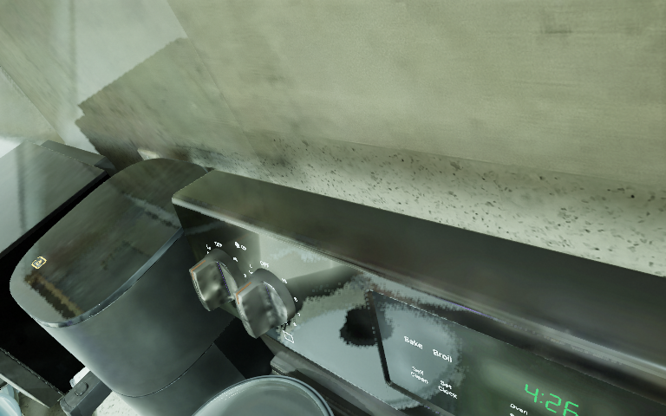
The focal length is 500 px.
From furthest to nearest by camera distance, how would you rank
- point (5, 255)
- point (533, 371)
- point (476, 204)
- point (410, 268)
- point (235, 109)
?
point (5, 255)
point (235, 109)
point (476, 204)
point (410, 268)
point (533, 371)

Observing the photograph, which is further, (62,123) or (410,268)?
(62,123)

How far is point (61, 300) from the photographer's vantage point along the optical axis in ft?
1.752

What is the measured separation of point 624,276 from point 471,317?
3.24 inches

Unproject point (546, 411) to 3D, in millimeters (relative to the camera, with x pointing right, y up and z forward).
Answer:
(120, -114, 278)

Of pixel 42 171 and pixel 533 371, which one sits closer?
pixel 533 371

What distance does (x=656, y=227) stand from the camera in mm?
302

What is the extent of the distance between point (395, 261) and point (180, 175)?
1.302 ft

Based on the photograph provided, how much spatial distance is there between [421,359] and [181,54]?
15.71 inches

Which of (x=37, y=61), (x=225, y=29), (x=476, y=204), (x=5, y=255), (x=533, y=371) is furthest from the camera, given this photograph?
(x=37, y=61)

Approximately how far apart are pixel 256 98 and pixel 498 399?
34.7 cm

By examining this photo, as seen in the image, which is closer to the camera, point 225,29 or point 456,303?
point 456,303

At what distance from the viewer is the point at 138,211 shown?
60.9cm

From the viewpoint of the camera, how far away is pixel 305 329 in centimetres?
43.6

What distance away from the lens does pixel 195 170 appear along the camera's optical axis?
62.7 centimetres

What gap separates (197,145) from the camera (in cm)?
68.4

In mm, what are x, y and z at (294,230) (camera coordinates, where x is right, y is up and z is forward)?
(-30, -17, 387)

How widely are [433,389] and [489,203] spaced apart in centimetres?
14.5

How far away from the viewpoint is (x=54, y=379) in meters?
0.810

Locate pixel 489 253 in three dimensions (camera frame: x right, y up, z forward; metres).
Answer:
(0.096, -0.028, 0.304)

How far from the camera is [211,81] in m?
0.531

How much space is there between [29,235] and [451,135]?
2.198 ft

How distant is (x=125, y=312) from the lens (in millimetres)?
514
